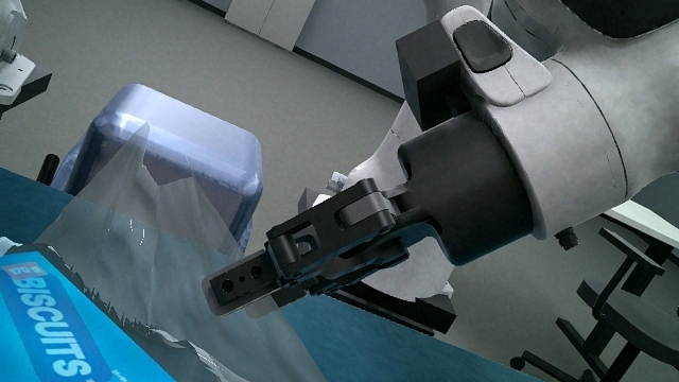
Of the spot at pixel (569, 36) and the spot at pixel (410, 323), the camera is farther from the spot at pixel (410, 323).
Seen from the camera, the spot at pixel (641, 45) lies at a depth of 13.2 in.
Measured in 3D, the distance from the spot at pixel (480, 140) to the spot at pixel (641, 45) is 3.6 in.
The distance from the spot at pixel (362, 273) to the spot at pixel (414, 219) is 2.6 in.
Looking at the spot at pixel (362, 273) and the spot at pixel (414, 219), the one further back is the spot at pixel (362, 273).
